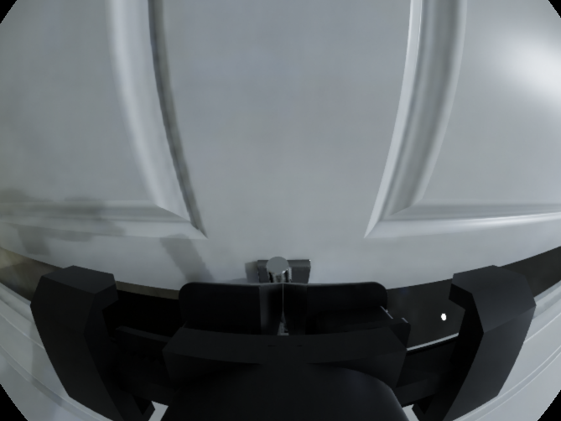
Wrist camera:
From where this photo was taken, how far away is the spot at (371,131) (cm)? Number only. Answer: 16.8
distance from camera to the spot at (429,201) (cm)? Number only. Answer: 21.5
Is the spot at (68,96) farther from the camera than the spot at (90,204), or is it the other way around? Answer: spot at (90,204)
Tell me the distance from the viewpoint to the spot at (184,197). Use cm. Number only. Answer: 22.3
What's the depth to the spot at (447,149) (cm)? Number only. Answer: 17.4
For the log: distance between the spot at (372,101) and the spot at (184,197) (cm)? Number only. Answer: 19.5
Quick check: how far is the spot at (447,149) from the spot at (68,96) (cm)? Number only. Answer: 36.8
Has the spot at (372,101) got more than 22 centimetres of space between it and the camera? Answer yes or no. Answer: No
